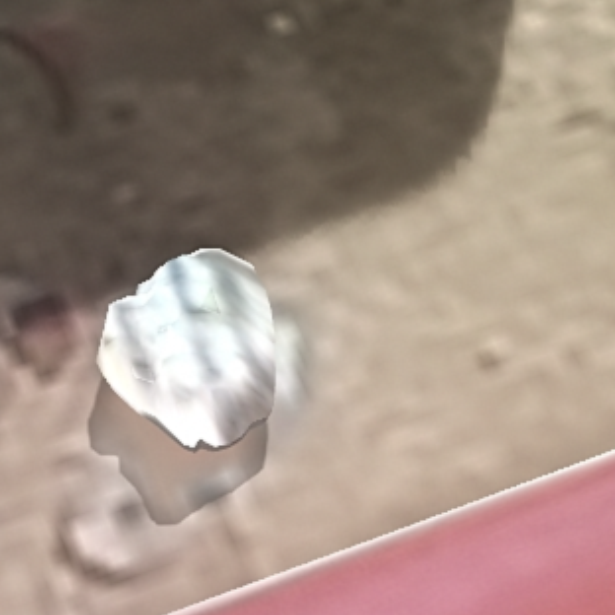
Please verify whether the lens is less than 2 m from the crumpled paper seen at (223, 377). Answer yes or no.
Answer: yes
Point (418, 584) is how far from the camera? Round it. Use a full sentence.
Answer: From the viewpoint of this photo, point (418, 584) is 1.09 m away.
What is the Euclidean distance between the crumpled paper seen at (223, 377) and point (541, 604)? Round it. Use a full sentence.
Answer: Between the crumpled paper seen at (223, 377) and point (541, 604), the distance is 0.16 m.
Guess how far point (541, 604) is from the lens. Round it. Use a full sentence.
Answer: Point (541, 604) sits 1.08 m from the camera.
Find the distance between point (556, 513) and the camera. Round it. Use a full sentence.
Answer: Measured from the camera, point (556, 513) is 1.10 m away.
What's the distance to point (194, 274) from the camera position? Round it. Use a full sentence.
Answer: From the viewpoint of this photo, point (194, 274) is 1.17 m away.
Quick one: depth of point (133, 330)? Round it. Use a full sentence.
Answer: From the viewpoint of this photo, point (133, 330) is 1.16 m away.
